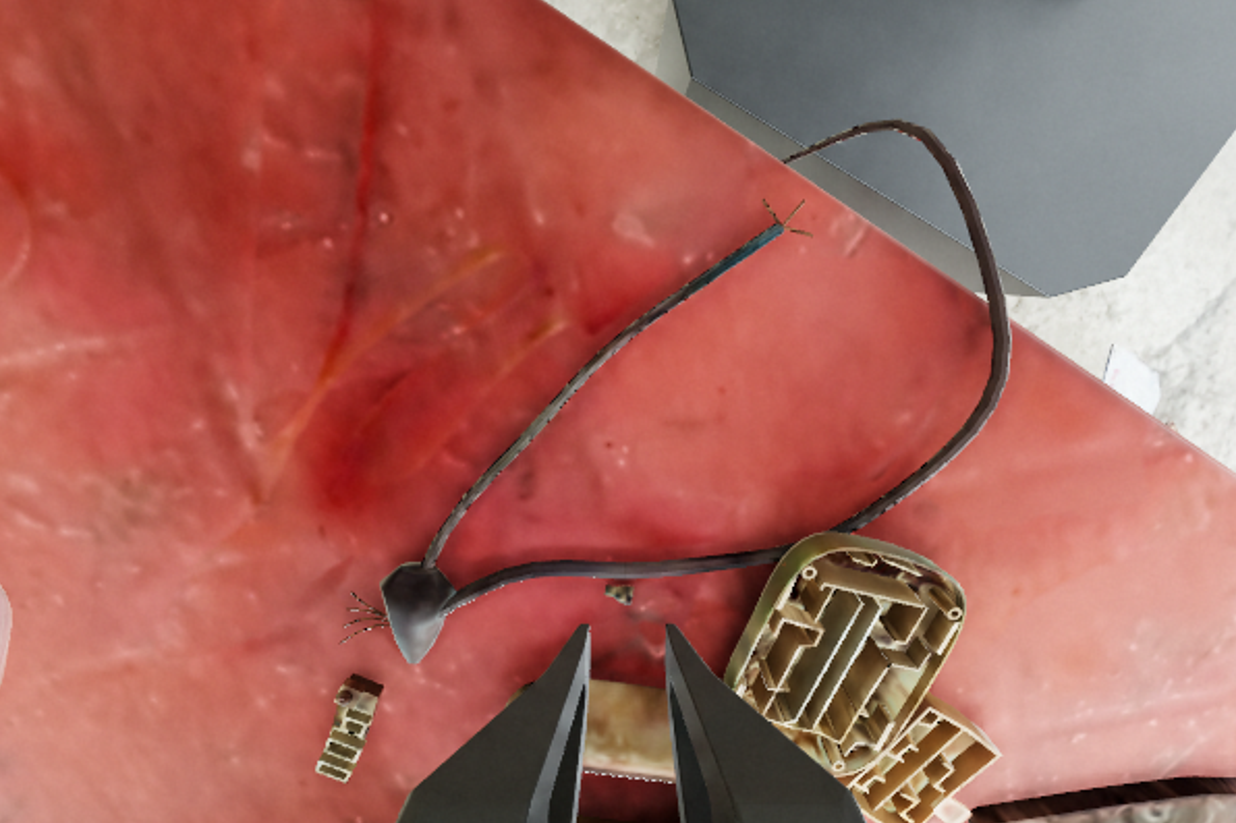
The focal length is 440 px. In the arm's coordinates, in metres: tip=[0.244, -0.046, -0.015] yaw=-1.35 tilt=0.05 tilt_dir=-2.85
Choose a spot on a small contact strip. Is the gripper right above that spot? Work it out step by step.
Small contact strip: at (355, 724)
Going straight down, the gripper lands at: (627, 614)
Gap right in the picture ≈ -0.093 m
Gap up in the picture ≈ -0.039 m
Picture right, in the arm's axes = (cos(yaw), sin(yaw)) = (cos(-1.35), sin(-1.35)) = (0.219, -0.976)
Picture up, in the arm's axes = (-sin(yaw), cos(yaw)) = (0.976, 0.219)
Move = gap right * picture right + gap up * picture up = -0.093 * (0.219, -0.976) + (-0.039) * (0.976, 0.219) = (-0.058, 0.082) m
Target = tip + move = (0.244, -0.046) + (-0.058, 0.082) = (0.186, 0.036) m
Length of the move = sqrt((-0.058)^2 + 0.082^2) = 0.100 m
Lined up (within 0.02 m)? 0.100 >= 0.02, so no
